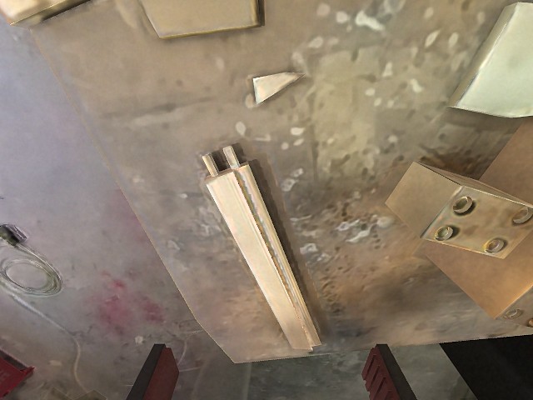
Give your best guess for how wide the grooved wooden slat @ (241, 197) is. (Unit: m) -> Approximately 0.040 metres.
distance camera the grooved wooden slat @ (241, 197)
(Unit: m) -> Approximately 0.189 metres.
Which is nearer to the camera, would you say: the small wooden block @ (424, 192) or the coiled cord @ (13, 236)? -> The small wooden block.
